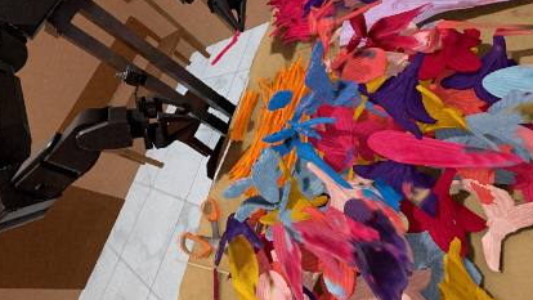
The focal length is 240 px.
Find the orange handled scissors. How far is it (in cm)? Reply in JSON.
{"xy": [209, 242], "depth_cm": 51.8}
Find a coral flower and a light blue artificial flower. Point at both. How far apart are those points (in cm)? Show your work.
Coral flower: at (370, 63), depth ≈ 33.5 cm
Light blue artificial flower: at (272, 201), depth ≈ 32.7 cm
Gap in the image plane ≈ 23.1 cm
Depth gap = 33.5 - 32.7 = 0.8 cm
Distance = sqrt(gap in the image plane^2 + depth gap^2) = sqrt(23.1^2 + 0.8^2) = 23.1 cm
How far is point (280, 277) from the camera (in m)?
0.332
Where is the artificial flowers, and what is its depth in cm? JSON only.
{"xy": [394, 253], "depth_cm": 25.0}
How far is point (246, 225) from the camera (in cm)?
38.2
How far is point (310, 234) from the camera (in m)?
0.282
